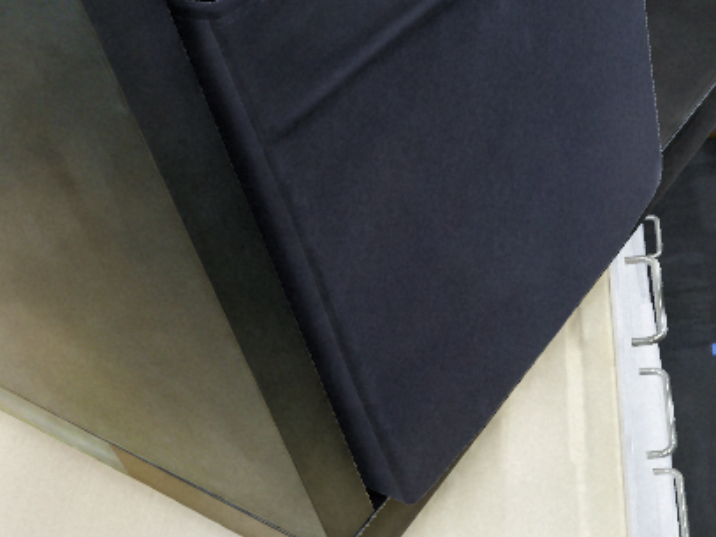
Question: What depth does the camera see the surface at (164, 495) at?
Answer: 779mm.

Question: What distance is the surface at (236, 467) from the camera at?
Answer: 656mm.

Question: For this image, determine the depth of the surface at (678, 261).
Answer: 2084mm.

Question: Is the gap between the camera and the surface at (176, 483) smaller than 1600mm? True or false?
Answer: True.

Question: how much further back is the surface at (507, 152) compared to the surface at (175, 178)
Answer: 148mm.

Question: Next, the distance between the surface at (496, 426) and the surface at (236, 467).
Answer: 181mm.

Question: Depth to the surface at (496, 426), please.
Answer: 744mm.

